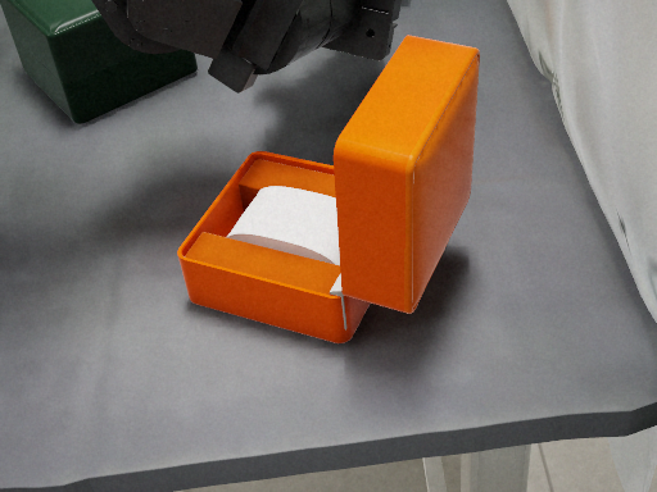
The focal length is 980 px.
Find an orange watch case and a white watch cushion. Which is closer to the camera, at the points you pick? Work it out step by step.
Orange watch case: at (407, 222), depth ≈ 44.2 cm
White watch cushion: at (299, 222), depth ≈ 54.1 cm
Comparison: 44.2 < 54.1
Closer to the camera: orange watch case
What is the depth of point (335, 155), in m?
0.432
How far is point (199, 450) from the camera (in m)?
0.488
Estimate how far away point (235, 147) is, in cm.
66.2
